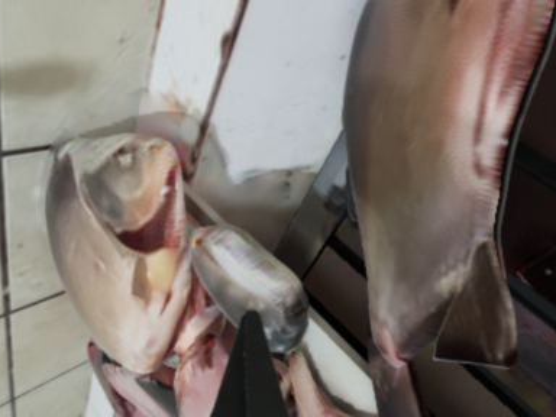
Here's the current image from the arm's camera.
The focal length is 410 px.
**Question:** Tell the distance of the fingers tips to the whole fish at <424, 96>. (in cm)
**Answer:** 21 cm

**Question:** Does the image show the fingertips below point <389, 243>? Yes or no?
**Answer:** yes

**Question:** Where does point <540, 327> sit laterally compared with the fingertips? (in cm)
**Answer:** right 24 cm

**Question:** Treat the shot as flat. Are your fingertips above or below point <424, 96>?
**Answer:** below

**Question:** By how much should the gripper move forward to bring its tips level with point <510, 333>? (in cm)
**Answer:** 4 cm

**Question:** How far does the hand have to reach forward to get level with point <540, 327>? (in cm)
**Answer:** 12 cm

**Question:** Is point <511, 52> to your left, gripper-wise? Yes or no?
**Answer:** no

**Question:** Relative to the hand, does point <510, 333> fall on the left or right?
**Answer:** right

